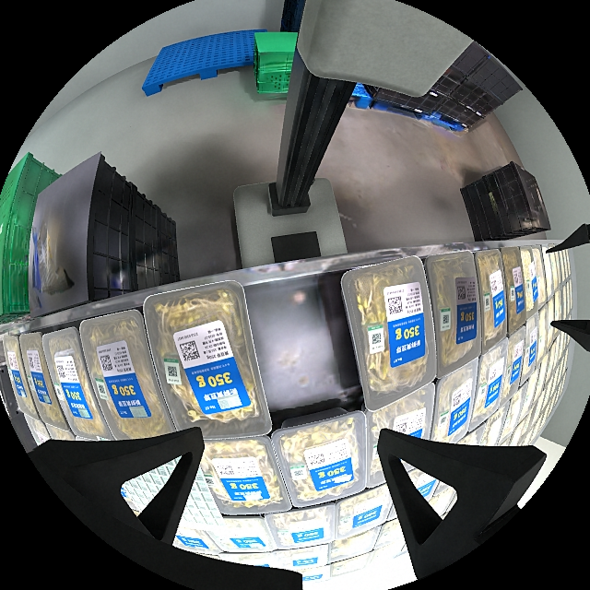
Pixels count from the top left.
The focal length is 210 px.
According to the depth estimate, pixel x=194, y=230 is 101.7 centimeters from the camera.
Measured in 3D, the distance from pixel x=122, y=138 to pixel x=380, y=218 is 196.8 centimeters.
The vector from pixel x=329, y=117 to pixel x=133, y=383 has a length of 57.2 centimeters.
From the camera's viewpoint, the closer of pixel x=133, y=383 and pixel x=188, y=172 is pixel x=133, y=383.
